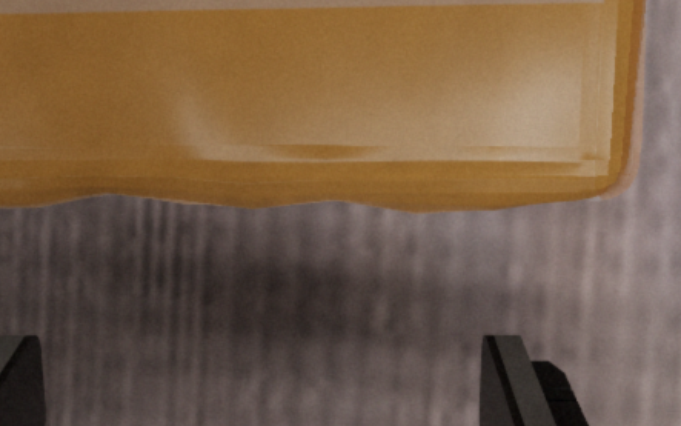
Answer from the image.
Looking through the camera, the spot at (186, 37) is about 0.190 m away.
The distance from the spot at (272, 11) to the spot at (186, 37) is 0.017 m.
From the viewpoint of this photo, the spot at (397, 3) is 0.184 m away.
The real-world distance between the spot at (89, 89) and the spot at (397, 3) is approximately 0.060 m.
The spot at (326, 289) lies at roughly 0.267 m from the camera.
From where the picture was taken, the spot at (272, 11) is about 0.188 m away.
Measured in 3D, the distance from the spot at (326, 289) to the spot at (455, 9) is 0.103 m.
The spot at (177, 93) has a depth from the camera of 0.191 m.
